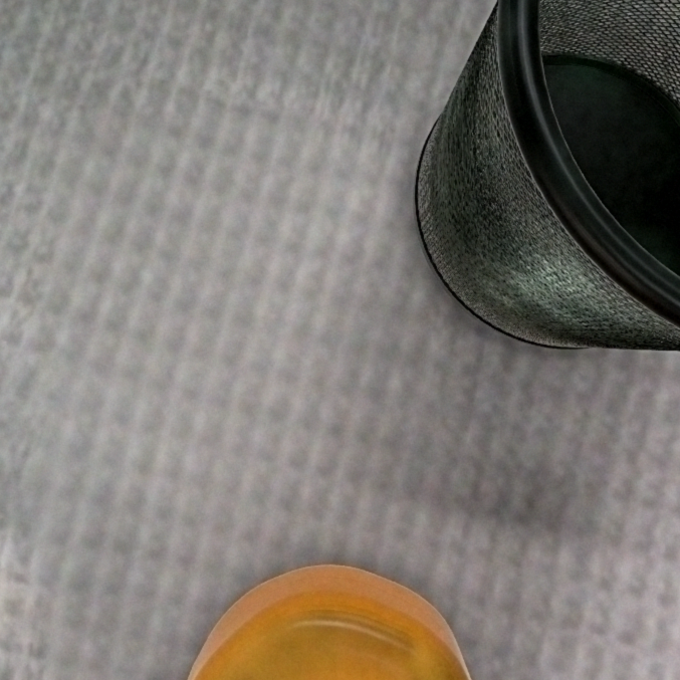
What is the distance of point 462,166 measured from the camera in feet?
0.365

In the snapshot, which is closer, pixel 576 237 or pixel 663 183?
pixel 576 237

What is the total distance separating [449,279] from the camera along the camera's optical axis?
0.515ft

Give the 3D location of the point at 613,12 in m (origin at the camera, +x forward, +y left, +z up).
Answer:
(0.143, -0.064, 0.077)

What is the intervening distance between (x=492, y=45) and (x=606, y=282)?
38 mm

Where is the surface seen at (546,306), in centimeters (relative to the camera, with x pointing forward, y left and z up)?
(11.4, -3.8, 0.6)

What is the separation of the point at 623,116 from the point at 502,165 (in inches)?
3.86

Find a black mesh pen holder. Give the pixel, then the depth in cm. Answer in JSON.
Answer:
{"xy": [624, 174], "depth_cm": 16.6}

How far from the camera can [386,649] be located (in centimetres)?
13.1

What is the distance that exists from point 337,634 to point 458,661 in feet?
0.092

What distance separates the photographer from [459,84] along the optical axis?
0.388 ft

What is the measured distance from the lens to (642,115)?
167 millimetres

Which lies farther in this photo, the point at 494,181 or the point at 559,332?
the point at 559,332

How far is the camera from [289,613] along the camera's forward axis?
0.437 ft

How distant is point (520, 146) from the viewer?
0.251 feet

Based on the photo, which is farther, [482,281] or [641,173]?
[641,173]

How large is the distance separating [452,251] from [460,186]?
0.084 feet

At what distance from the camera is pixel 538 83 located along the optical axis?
0.244ft
